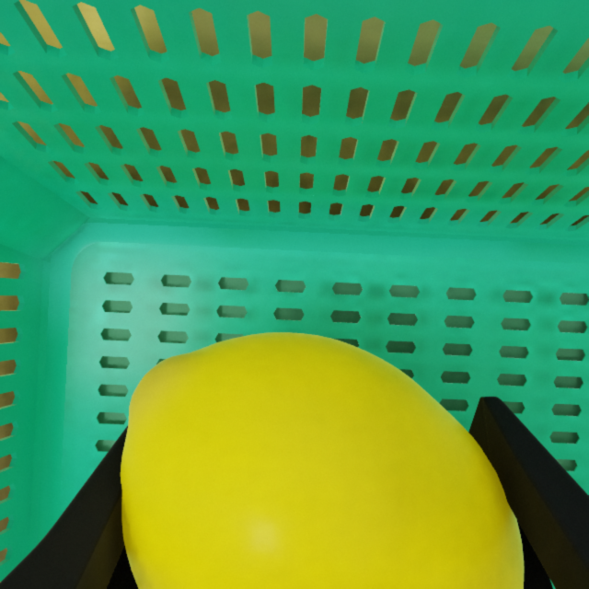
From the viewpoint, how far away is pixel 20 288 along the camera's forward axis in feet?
0.514

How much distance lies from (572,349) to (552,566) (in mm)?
107

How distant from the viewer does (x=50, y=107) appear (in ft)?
0.354

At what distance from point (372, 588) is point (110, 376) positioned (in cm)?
11.4

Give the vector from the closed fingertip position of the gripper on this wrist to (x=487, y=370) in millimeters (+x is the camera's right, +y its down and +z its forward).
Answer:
(50, -3, 56)

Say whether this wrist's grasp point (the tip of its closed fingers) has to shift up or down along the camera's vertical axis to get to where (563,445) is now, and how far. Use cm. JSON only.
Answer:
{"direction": "down", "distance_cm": 1.9}

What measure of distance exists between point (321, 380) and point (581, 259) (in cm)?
11.7

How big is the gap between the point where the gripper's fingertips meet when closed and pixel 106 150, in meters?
0.068

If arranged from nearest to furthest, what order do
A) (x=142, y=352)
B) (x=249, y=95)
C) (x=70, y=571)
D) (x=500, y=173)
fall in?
1. (x=70, y=571)
2. (x=249, y=95)
3. (x=500, y=173)
4. (x=142, y=352)

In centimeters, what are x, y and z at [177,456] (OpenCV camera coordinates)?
(-1.6, 2.2, 8.1)

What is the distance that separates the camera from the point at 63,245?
16.9 centimetres

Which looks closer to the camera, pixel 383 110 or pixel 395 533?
pixel 395 533

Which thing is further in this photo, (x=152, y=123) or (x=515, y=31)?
(x=152, y=123)

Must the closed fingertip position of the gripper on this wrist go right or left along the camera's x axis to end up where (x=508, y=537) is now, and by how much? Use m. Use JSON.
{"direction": "right", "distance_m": 0.027}

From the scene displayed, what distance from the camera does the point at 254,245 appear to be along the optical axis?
0.558 ft

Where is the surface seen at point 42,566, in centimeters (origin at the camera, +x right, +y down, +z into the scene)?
(-3.1, 3.4, 7.6)

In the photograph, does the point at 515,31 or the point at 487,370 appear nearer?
the point at 515,31

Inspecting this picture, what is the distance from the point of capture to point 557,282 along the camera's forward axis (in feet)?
0.561

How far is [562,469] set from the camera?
0.292 ft

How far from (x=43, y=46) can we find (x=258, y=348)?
55 millimetres

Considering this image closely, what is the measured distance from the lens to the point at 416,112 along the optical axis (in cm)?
10.3

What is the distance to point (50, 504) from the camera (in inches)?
6.74

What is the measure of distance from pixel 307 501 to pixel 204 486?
0.013 meters

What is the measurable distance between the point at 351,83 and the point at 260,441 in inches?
2.20

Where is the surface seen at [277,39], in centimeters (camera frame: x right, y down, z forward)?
(-0.2, -3.6, 8.5)

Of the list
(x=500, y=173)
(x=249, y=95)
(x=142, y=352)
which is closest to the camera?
(x=249, y=95)

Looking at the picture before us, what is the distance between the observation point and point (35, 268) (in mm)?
162
